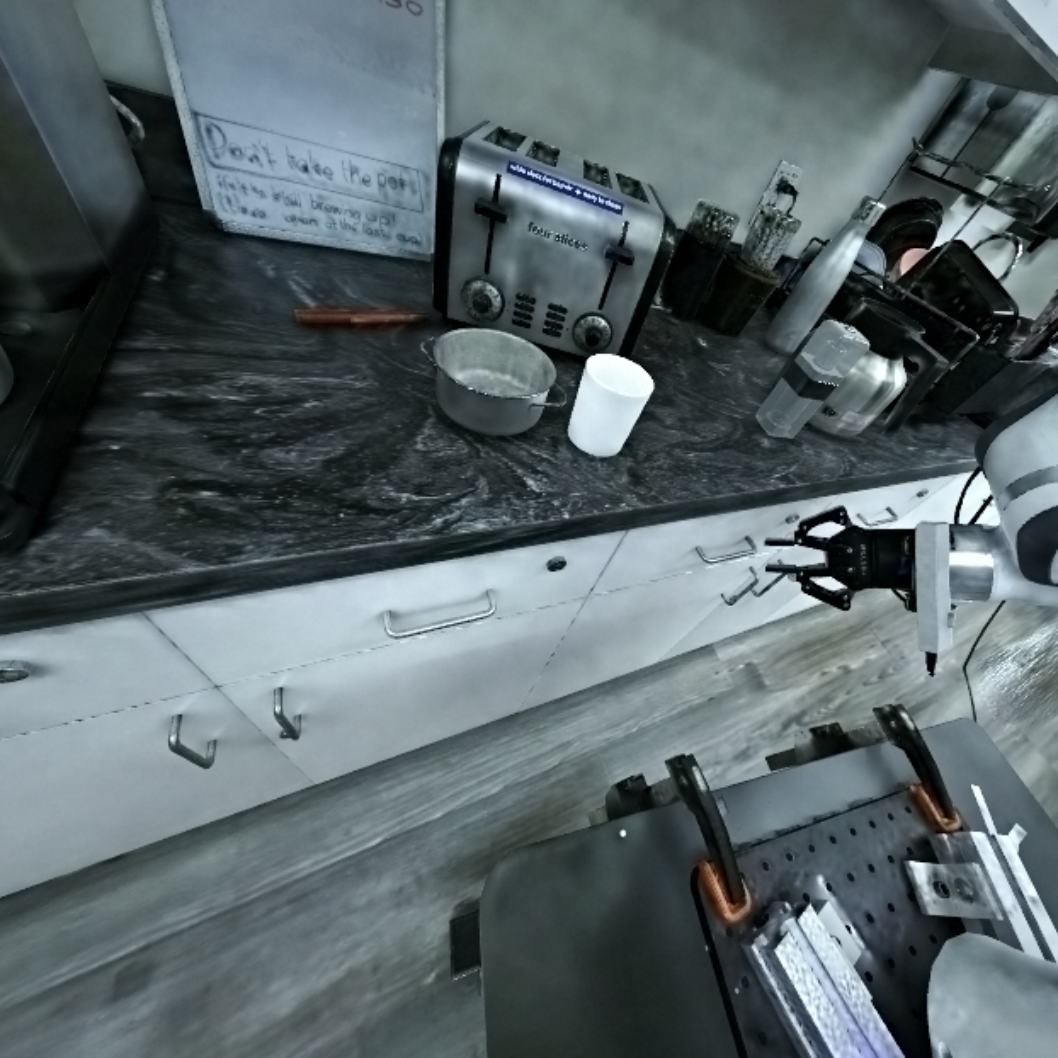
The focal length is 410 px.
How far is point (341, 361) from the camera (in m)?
0.428
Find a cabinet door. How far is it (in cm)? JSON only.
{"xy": [398, 699], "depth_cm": 60.2}
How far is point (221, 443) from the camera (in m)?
0.324
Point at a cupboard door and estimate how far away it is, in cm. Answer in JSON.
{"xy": [618, 614], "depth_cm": 68.8}
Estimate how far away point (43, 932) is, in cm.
65.0
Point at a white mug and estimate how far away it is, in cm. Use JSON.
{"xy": [613, 395], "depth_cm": 39.0}
